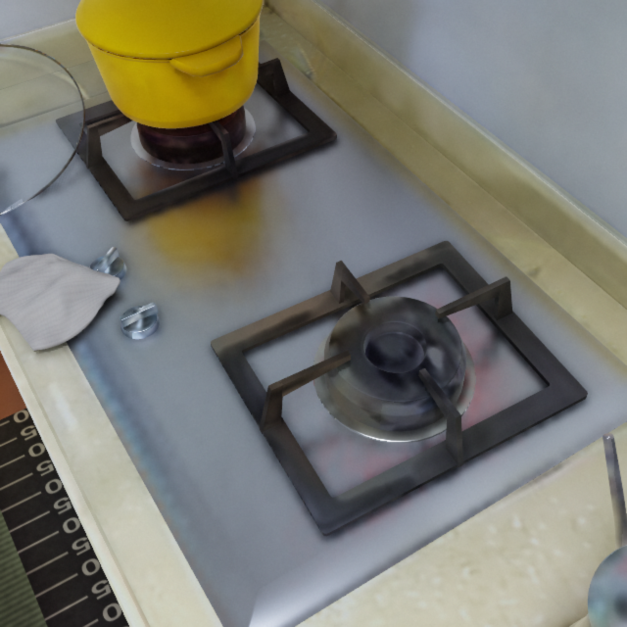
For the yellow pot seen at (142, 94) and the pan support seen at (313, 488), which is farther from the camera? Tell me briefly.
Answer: The yellow pot is farther.
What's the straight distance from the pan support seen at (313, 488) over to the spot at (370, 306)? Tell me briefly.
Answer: About 19.2 cm apart.
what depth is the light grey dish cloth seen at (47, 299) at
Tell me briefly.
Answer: Roughly 86.2 cm.
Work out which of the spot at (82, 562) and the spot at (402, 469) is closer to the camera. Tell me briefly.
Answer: The spot at (402, 469) is nearer.
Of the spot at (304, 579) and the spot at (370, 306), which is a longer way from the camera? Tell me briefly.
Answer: The spot at (370, 306), by depth.
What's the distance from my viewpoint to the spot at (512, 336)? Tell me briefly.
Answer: 83.0 cm from the camera.
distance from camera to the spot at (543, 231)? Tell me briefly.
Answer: Somewhere near 93.8 cm.
